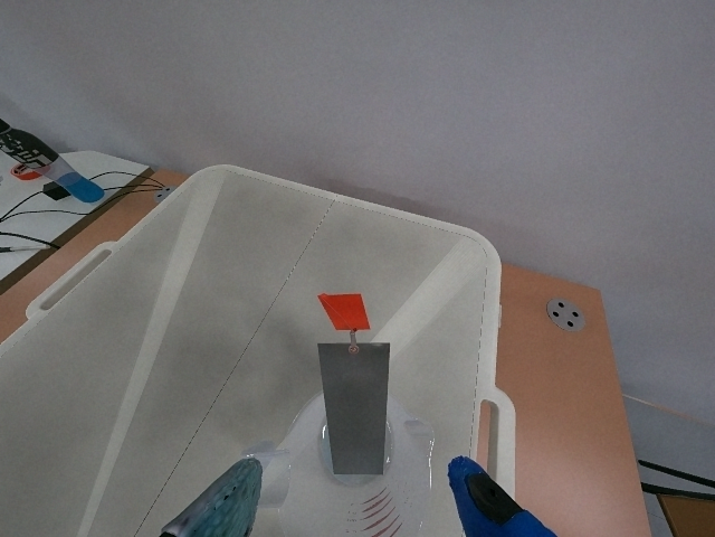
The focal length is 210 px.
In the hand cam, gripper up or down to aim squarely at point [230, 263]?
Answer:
Up.
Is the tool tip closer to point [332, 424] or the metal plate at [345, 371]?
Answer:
The metal plate at [345, 371].
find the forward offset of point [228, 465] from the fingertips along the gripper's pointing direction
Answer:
~7.2cm.
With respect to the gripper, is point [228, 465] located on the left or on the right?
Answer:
Left.
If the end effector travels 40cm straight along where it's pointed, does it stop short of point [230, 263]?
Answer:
No.
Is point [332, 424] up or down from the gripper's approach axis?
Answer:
Down.
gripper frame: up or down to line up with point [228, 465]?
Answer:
Down.
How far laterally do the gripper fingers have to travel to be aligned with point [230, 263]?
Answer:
Left 17.8cm.
